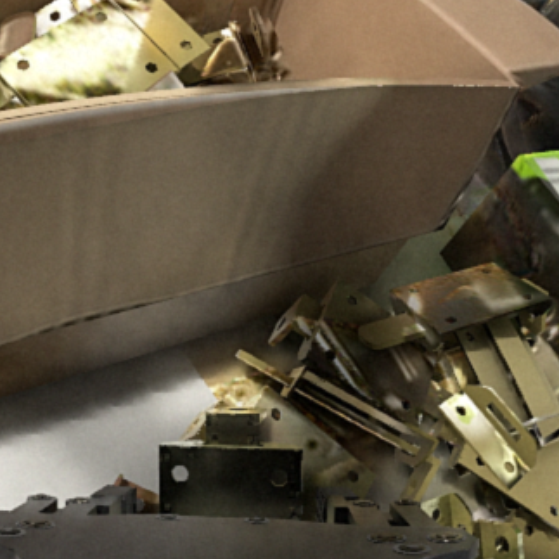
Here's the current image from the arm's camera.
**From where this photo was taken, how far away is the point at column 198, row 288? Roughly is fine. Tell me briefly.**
Looks like 0.16 meters.

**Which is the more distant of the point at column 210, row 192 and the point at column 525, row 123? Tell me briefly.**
The more distant is the point at column 525, row 123.

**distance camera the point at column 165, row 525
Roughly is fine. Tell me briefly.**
Looks like 0.09 meters.

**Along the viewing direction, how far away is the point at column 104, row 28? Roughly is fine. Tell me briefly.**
Around 0.18 meters.

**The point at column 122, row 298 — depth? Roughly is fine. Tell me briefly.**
Estimated at 0.14 meters.

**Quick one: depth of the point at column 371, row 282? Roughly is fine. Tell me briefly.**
It's roughly 0.26 meters from the lens.

